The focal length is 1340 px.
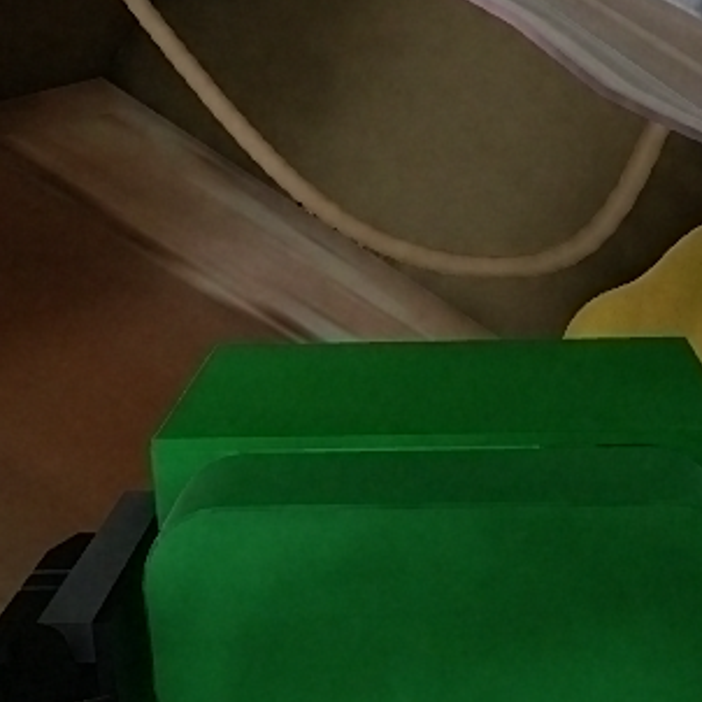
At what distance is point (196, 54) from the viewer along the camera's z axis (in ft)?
1.489

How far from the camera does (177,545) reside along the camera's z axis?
0.408ft

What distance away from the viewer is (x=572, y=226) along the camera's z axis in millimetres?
421

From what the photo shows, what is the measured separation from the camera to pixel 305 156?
0.446 m

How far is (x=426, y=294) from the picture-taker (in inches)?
17.14

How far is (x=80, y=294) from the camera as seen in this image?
0.326m

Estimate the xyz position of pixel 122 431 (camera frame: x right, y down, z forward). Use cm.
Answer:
(-4.6, 1.7, 27.7)

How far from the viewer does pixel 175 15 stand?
45.5 centimetres

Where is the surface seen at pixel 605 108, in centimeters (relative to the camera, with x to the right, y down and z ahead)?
(7.8, -7.4, 41.4)

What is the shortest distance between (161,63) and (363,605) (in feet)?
1.179

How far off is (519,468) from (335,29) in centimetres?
32.9

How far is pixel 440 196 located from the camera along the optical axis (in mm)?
434

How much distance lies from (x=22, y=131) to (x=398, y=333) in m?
0.123
